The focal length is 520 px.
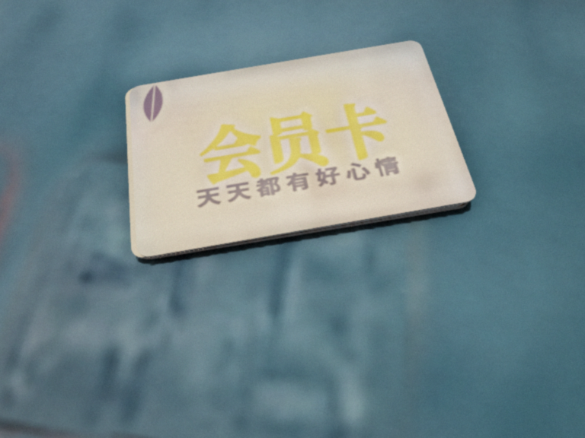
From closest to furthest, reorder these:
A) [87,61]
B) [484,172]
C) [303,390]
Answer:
[303,390] < [484,172] < [87,61]

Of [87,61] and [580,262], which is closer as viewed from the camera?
[580,262]

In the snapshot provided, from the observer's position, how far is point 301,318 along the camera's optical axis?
0.123 meters

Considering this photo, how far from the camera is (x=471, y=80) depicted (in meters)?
0.154

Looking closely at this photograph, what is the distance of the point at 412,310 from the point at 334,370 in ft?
0.077

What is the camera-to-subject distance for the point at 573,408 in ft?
0.369

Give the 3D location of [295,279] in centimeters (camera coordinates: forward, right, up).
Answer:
(12.7, 0.1, -1.5)

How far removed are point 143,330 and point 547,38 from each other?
0.144 meters

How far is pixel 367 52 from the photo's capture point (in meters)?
0.152

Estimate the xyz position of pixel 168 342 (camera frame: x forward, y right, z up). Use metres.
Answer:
(0.121, -0.029, -0.029)

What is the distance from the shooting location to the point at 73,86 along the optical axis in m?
0.157

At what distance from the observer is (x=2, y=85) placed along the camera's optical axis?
15.8 centimetres

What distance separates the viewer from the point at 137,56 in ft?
0.530

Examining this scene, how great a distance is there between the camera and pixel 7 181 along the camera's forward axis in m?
0.142

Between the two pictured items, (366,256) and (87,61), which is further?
(87,61)

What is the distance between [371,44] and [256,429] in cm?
11.5

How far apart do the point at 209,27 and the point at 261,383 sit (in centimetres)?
11.2

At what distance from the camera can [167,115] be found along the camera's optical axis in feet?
0.474

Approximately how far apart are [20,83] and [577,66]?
6.59 inches

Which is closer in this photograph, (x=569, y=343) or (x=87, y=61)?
(x=569, y=343)

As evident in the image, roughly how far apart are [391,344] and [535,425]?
0.110 feet

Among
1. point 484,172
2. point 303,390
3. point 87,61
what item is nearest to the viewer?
point 303,390

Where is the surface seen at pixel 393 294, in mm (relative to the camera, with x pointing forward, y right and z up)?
(125, 24, -18)
